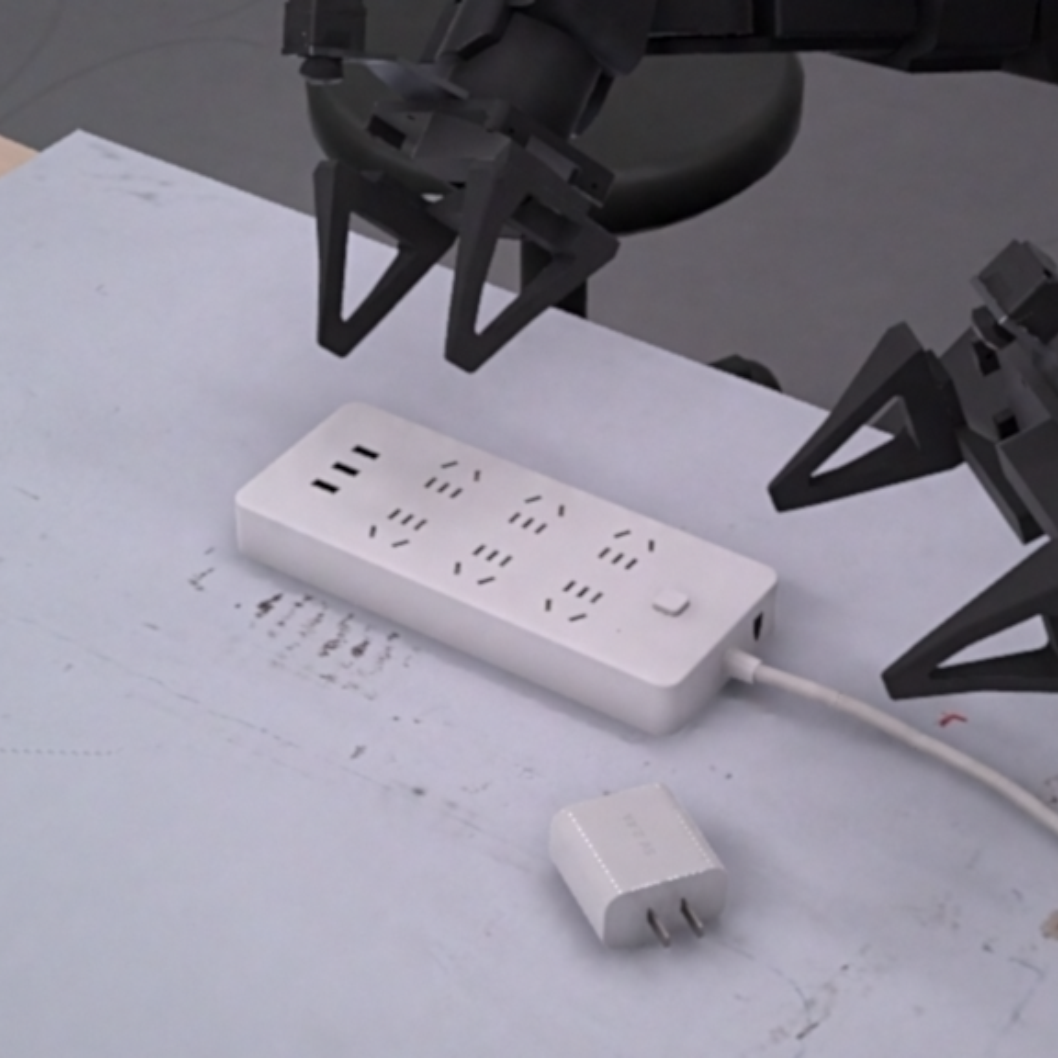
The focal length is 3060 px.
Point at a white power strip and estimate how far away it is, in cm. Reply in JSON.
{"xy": [641, 583], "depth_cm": 121.0}
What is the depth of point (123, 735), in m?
1.177
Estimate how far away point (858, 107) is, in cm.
277.1
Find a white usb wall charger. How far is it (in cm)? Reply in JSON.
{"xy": [632, 838], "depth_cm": 109.3}
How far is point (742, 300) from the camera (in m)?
2.524
